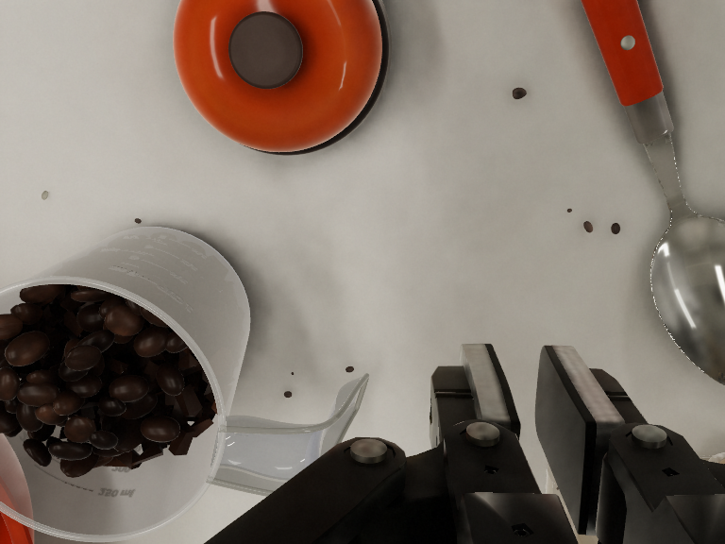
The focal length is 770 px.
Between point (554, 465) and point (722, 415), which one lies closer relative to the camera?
point (554, 465)

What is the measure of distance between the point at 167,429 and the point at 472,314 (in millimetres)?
118

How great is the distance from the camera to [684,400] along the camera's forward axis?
0.296 meters

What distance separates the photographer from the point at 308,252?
0.285 meters

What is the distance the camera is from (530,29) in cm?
25.6

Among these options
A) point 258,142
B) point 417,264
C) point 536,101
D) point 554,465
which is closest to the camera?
point 554,465

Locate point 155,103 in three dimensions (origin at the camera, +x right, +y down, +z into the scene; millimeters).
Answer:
(-73, -59, 270)

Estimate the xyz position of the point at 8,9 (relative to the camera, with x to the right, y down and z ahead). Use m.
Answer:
(-0.121, -0.089, 0.262)

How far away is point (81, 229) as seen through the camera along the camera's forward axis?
0.939ft

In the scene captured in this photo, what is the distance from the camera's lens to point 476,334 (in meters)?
0.292

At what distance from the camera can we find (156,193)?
0.919 ft

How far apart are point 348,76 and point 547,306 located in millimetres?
117

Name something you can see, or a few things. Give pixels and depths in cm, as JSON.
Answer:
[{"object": "red handled spoon", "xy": [623, 35], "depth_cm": 24.4}]

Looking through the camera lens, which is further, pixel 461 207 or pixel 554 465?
pixel 461 207

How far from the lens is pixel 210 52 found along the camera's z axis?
226 millimetres

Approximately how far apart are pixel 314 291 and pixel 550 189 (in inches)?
3.70

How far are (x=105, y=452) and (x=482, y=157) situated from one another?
0.161 metres

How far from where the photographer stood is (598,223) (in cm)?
27.6
